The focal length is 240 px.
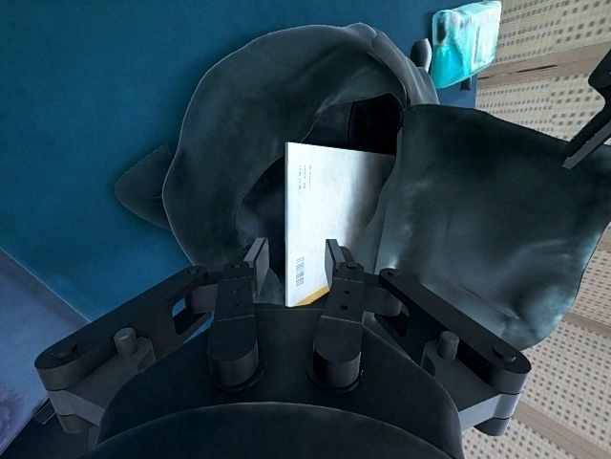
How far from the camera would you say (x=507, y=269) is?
0.214 m

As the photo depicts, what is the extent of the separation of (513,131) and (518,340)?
188 mm

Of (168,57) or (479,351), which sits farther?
(168,57)

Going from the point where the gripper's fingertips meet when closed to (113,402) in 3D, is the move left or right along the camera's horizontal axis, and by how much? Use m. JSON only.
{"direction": "left", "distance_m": 0.038}

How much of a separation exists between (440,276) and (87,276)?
294mm

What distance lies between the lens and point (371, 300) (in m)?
0.110

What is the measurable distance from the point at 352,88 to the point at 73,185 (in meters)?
0.209

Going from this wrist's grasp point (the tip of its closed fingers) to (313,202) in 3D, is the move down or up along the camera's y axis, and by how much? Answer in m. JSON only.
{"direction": "up", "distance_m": 0.041}

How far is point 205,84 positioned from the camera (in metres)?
0.150

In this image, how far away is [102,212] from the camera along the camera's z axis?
16.0 cm

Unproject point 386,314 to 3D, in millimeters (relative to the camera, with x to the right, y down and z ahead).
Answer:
(37, 39, 110)

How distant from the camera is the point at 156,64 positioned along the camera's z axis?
158mm

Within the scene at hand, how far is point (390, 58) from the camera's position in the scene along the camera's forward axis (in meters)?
0.203

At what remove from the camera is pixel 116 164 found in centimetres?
15.9

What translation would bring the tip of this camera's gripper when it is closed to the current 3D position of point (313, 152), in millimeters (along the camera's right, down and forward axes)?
(13, -82, 45)

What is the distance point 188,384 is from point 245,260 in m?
0.068

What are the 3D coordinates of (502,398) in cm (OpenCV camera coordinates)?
(5.3, 4.5, 6.4)

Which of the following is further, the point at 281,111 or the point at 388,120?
the point at 388,120

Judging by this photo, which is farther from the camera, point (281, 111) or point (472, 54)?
point (472, 54)

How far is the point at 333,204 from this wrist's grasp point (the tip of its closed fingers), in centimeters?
9.9

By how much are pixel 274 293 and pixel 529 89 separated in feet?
3.454

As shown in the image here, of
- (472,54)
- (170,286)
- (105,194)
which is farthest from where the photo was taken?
(472,54)

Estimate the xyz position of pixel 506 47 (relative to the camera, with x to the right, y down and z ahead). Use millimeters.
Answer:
(642, -581, 757)

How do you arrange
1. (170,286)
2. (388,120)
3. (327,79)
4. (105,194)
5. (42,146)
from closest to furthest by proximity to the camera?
(170,286) → (42,146) → (105,194) → (327,79) → (388,120)

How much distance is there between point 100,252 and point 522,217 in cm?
33.1

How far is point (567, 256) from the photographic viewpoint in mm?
196

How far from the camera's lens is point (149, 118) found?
6.43 inches
